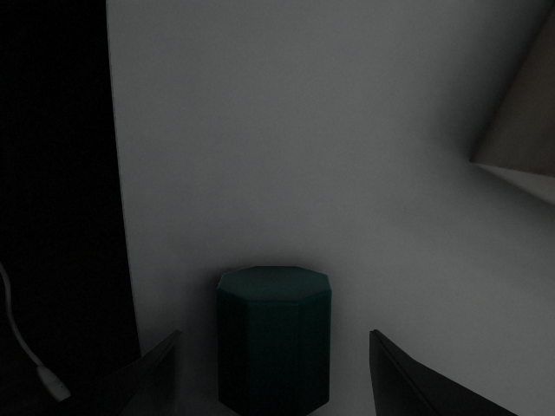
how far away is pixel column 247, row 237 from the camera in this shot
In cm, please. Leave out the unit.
18.8
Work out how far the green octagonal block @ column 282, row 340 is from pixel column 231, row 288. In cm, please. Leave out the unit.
2.4
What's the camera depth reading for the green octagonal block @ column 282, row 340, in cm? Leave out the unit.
15.4
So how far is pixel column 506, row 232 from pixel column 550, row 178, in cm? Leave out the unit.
5.8
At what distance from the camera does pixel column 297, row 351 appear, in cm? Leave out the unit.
15.4
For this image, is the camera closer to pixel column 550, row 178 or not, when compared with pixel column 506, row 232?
Yes.
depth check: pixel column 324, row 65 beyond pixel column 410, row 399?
Yes.
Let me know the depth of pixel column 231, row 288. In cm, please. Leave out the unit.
16.3
